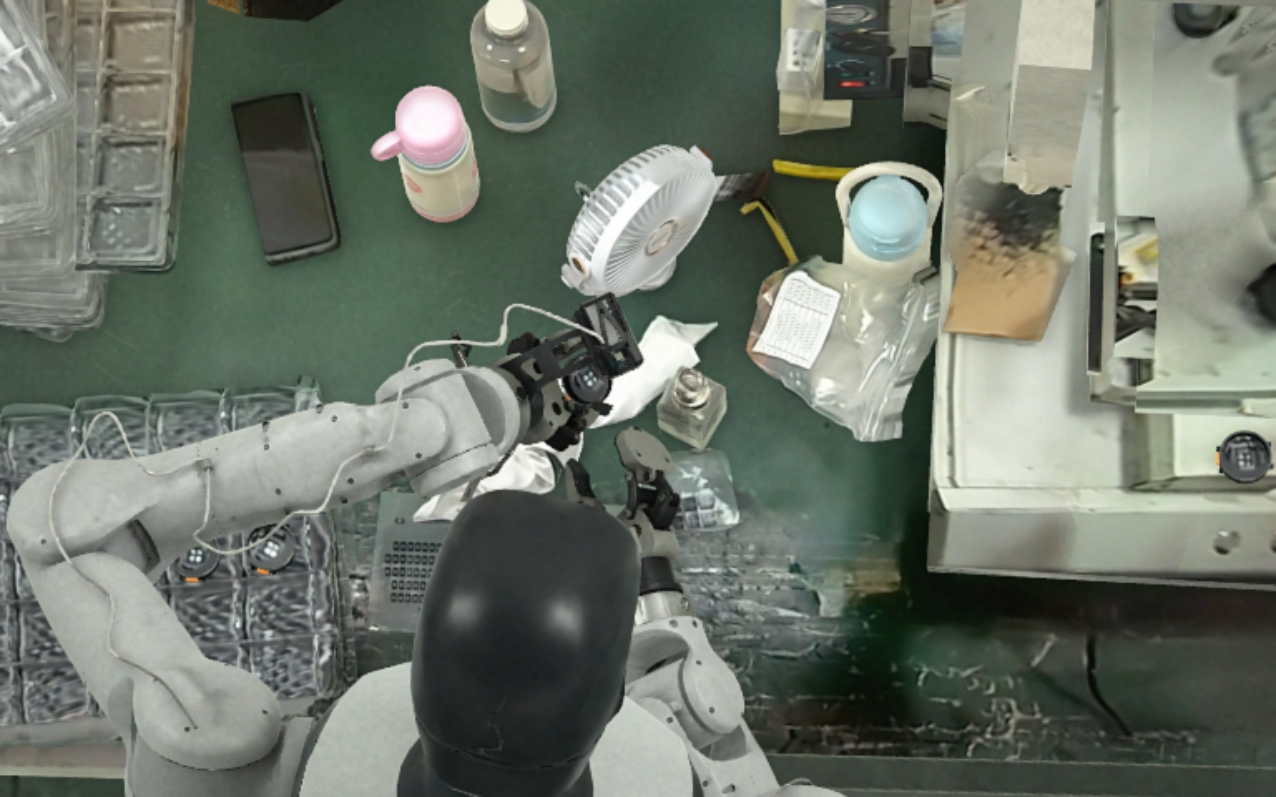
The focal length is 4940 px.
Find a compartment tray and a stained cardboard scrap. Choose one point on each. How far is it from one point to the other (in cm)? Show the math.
Compartment tray: pixel (123, 70), depth ≈ 451.9 cm
Stained cardboard scrap: pixel (997, 286), depth ≈ 441.7 cm
Offset across the image ≈ 81.7 cm
Depth offset = 451.9 - 441.7 = 10.2 cm
Straight-line distance = sqrt(offset across the image^2 + depth offset^2) = sqrt(81.7^2 + 10.2^2) = 82.3 cm
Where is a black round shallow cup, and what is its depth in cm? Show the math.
Position in the image: (1255, 450)
Edges: (1216, 460), (1270, 453)
Size in pixels = sqrt((1270 - 1216)^2 + (460 - 453)^2) = 54 px
Physical size ≈ 5.1 cm
Distance = focal length * physical size / size in pixels = 4940 * 5.1 / 54 = 466.6 cm
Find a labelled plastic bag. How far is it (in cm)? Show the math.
Position in the image: (826, 344)
Edges: (747, 342), (928, 353)
Size in pixels = sqrt((928 - 747)^2 + (353 - 342)^2) = 181 px
Physical size ≈ 17.3 cm
Distance = focal length * physical size / size in pixels = 4940 * 17.3 / 181 = 472.2 cm
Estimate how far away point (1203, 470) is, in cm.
437.3
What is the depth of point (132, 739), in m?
3.988
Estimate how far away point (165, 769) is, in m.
3.886
